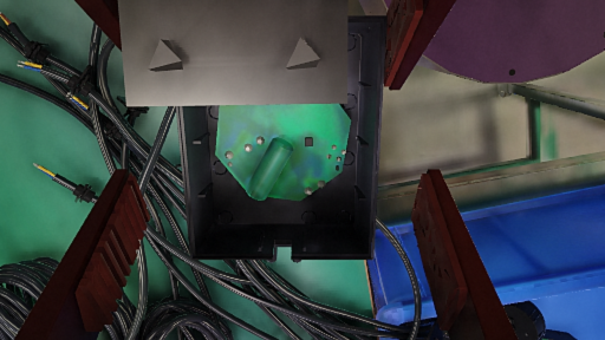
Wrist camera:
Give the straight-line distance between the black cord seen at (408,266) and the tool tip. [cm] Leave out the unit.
23.8
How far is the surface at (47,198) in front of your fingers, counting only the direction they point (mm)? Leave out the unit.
133
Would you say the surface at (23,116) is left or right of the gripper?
left
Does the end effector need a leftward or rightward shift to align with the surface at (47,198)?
left
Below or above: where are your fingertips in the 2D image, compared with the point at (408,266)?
above
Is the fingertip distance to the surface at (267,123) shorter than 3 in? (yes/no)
yes
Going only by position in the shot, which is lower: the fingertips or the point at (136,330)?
the point at (136,330)
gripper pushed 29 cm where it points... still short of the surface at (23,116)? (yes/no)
no
